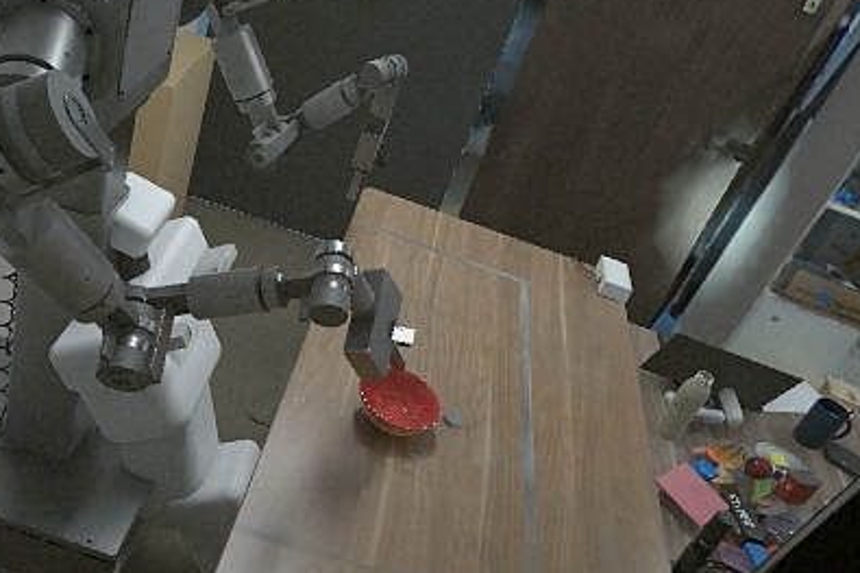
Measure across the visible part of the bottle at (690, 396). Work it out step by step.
Physical size ≈ 18.3 cm
Endpoints: (662, 436), (708, 372)
Apparent size = √((708 - 662)² + (436 - 372)²) = 79 px
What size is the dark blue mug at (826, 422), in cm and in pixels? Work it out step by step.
Physical size ≈ 13.4 cm
Endpoints: (807, 447), (841, 405)
Apparent size = √((841 - 807)² + (447 - 405)²) = 54 px
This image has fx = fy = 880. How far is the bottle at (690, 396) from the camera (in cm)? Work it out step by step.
Distance = focal length · physical size / apparent size = 880 · 18.3 / 79 = 203.8 cm
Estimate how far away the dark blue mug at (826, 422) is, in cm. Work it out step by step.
Distance = focal length · physical size / apparent size = 880 · 13.4 / 54 = 218.4 cm
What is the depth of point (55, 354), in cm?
161.0
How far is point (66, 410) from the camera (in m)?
1.833
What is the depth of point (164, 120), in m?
2.907
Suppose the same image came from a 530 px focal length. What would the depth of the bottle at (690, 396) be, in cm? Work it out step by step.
Distance = focal length · physical size / apparent size = 530 · 18.3 / 79 = 122.8 cm
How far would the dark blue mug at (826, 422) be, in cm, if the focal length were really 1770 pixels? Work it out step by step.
Distance = focal length · physical size / apparent size = 1770 · 13.4 / 54 = 439.2 cm
